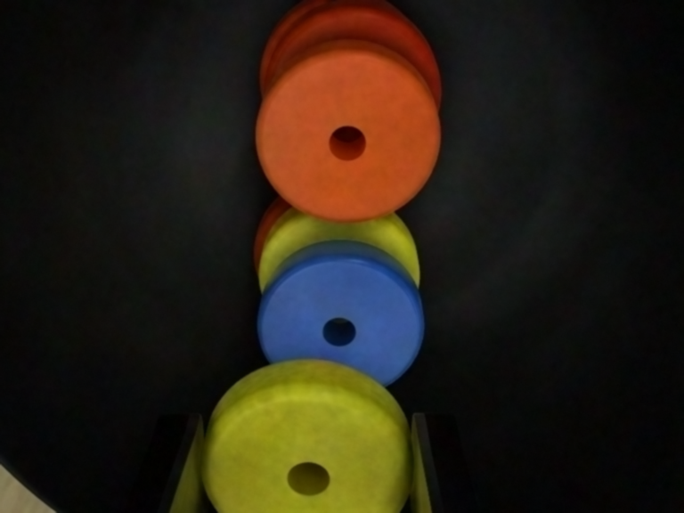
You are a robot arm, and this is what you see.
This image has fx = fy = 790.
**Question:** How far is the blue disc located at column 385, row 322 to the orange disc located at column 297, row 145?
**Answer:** That's roughly 0.045 metres.

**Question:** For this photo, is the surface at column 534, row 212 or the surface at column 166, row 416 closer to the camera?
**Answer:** Pretty sure it's the surface at column 166, row 416.

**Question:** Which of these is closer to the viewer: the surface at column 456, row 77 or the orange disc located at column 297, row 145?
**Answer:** The nearer one is the orange disc located at column 297, row 145.

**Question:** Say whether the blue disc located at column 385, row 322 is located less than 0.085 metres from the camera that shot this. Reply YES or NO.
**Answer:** NO

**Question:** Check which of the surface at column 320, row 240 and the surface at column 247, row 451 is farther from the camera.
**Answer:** Looks like the surface at column 320, row 240.

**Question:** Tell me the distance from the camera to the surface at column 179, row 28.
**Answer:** The depth is 0.177 metres.

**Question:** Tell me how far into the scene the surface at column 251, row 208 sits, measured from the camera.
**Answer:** It's roughly 0.199 metres from the lens.

